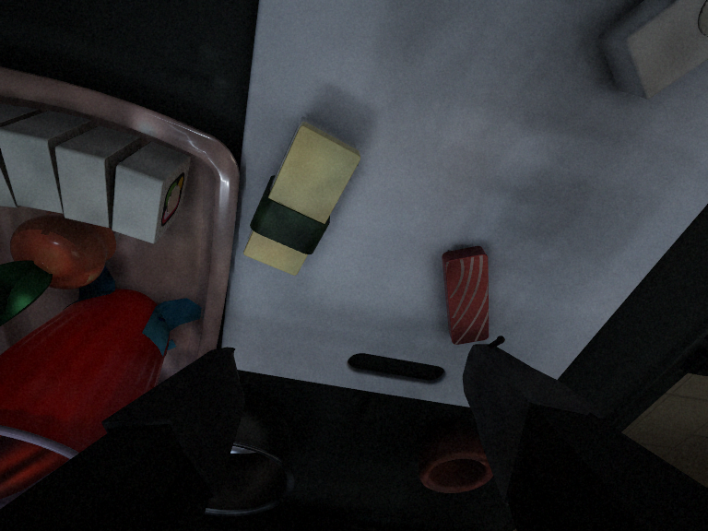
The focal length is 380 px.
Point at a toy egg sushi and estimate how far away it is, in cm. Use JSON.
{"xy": [288, 230], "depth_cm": 19.0}
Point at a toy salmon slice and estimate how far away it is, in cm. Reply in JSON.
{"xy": [465, 291], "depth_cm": 24.4}
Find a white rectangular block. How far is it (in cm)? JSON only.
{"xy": [23, 140], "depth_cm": 16.3}
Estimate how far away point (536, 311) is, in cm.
27.2
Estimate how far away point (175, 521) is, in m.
0.068
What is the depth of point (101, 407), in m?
0.186
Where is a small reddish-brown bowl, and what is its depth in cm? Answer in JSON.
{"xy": [455, 447], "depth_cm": 32.6}
